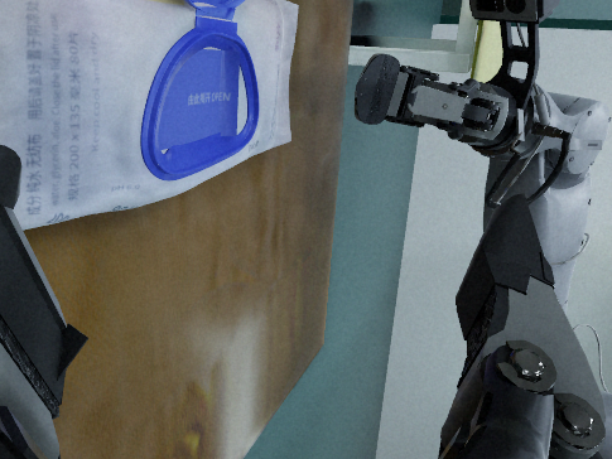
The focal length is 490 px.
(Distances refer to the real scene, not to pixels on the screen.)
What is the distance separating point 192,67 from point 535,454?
217 millimetres

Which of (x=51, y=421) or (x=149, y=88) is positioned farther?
(x=149, y=88)

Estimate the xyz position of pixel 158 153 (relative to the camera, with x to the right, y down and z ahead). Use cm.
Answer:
(-6.9, -3.6, 22.6)

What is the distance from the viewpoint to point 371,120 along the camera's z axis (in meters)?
0.432

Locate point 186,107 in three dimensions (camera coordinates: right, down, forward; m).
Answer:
(-0.059, -0.060, 0.238)

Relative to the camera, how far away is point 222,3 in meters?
0.252

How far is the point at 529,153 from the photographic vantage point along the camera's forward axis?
1.606 feet

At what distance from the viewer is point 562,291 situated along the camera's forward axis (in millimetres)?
575

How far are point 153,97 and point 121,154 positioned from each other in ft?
0.094

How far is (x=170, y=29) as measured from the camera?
0.215 m

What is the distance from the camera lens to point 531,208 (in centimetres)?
52.7

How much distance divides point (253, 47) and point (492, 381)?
0.835ft

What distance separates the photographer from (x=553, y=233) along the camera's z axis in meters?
0.535

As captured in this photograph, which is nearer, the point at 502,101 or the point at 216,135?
the point at 216,135

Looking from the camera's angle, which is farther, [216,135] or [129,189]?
[216,135]

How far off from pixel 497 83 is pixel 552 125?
64 mm

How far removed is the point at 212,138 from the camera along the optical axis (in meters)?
0.268
